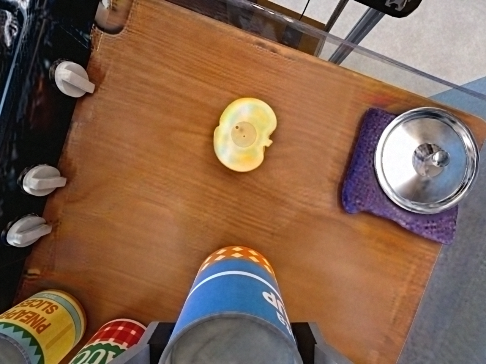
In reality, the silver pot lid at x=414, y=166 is 98mm wide.
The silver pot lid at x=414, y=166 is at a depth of 183mm.
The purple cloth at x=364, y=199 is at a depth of 187mm.
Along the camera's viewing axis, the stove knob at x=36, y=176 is 170mm out.
